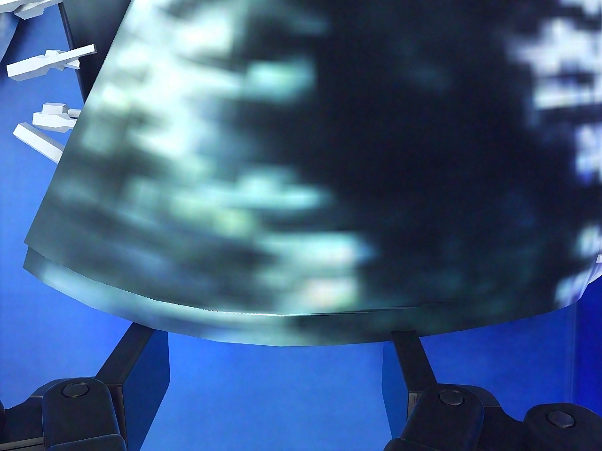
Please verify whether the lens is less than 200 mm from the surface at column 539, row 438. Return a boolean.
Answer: True
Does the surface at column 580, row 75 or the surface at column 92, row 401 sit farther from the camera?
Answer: The surface at column 580, row 75.
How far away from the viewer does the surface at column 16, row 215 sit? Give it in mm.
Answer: 234 mm.
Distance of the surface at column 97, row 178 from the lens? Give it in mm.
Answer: 131 mm.
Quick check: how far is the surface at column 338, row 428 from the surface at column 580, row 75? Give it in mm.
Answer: 160 mm.
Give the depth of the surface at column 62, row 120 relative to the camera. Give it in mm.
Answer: 146 mm.
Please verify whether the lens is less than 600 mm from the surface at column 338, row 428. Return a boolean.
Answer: True
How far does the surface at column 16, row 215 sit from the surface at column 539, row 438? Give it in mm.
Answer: 204 mm.
